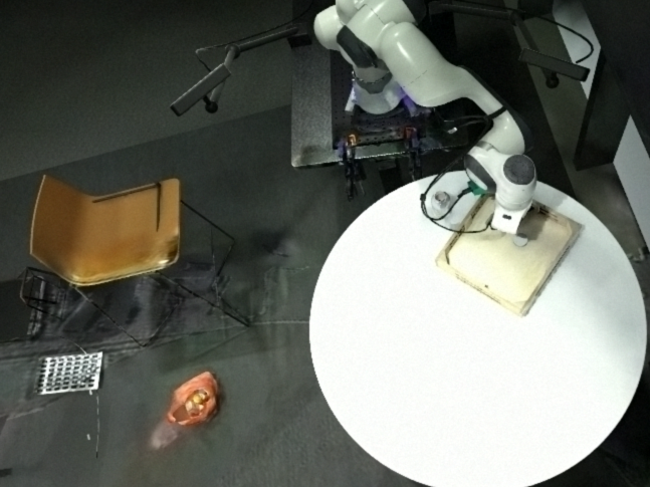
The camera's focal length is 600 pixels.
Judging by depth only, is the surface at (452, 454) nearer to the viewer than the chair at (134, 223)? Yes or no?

Yes.

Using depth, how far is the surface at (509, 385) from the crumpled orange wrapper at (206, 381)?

1.65 m.

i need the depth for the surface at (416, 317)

1.65 m.

